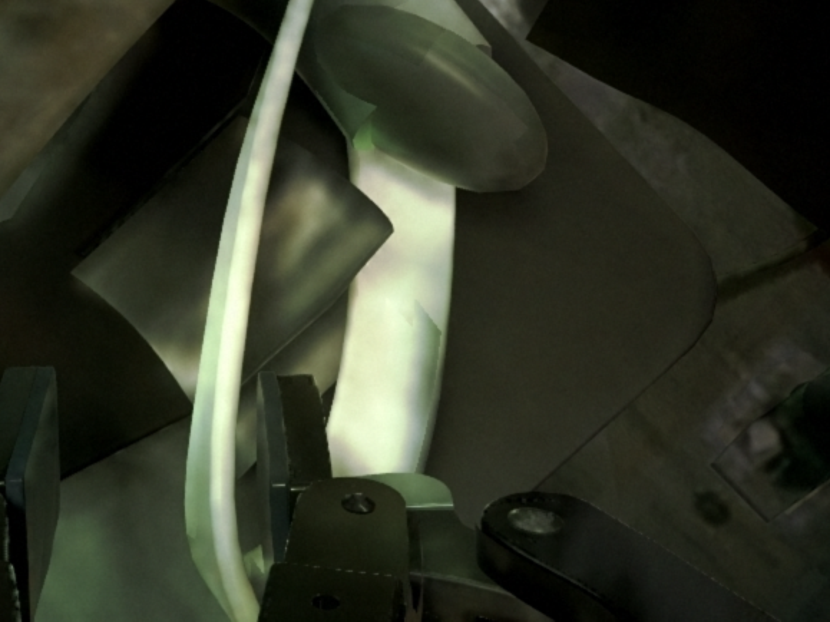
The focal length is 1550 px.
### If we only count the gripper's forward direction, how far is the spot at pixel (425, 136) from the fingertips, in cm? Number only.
2.8

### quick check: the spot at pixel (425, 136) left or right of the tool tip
right

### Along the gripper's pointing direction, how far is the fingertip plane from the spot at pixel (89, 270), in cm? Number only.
4.7

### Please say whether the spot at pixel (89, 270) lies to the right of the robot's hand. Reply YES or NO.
NO

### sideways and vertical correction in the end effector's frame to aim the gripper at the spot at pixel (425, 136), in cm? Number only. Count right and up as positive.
3.8, 3.5

